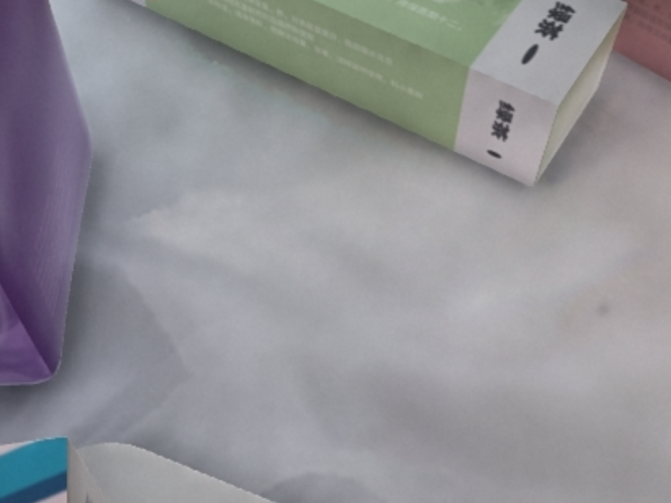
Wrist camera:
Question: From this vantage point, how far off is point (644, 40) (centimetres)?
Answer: 31.5 cm

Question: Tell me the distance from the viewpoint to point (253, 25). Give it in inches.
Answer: 12.1 in

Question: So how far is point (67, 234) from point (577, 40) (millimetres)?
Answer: 165 mm

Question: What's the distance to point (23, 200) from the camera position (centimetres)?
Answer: 21.4 cm

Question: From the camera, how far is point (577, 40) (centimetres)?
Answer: 27.4 cm

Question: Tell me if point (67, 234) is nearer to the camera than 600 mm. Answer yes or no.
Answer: Yes

